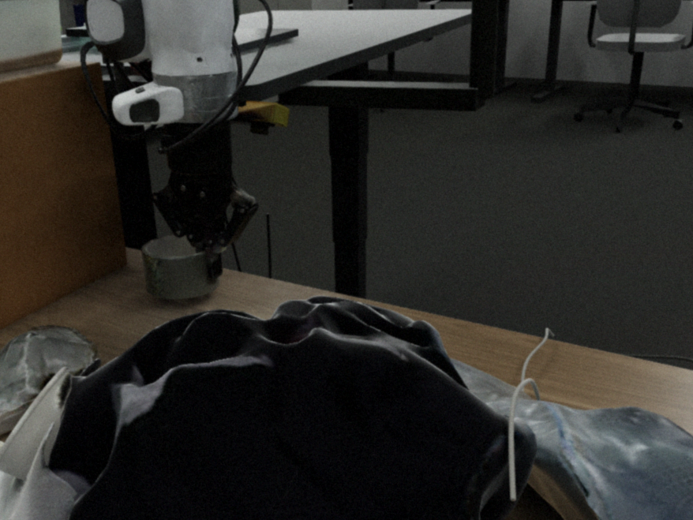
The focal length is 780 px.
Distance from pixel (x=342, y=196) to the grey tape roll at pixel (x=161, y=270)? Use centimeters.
Estimated: 132.9 centimeters.
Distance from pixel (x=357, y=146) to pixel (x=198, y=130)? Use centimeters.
Estimated: 135.6 centimeters.
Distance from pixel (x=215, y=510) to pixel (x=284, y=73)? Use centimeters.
Estimated: 79.0 centimeters.
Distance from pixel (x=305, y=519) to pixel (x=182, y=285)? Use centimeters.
Estimated: 51.5 centimeters.
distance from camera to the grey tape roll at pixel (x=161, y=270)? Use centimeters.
I'd say 87.3 centimeters.
